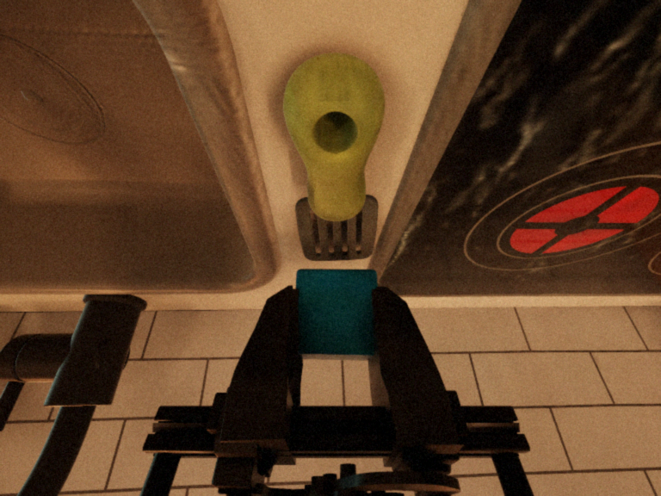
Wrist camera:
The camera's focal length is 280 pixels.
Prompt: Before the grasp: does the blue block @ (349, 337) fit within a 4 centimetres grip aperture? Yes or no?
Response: yes

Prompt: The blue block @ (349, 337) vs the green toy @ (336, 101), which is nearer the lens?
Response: Pretty sure it's the green toy.

